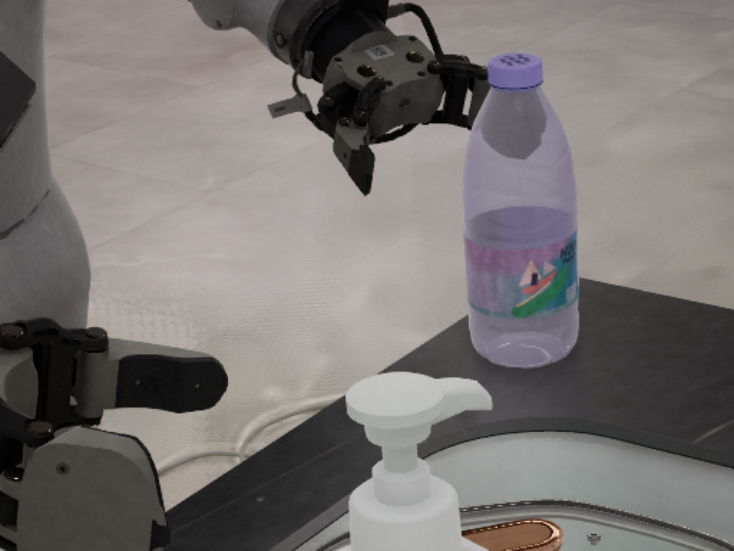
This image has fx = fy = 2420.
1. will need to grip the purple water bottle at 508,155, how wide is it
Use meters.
0.07
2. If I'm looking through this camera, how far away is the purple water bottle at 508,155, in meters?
1.47
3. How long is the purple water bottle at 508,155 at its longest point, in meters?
0.18
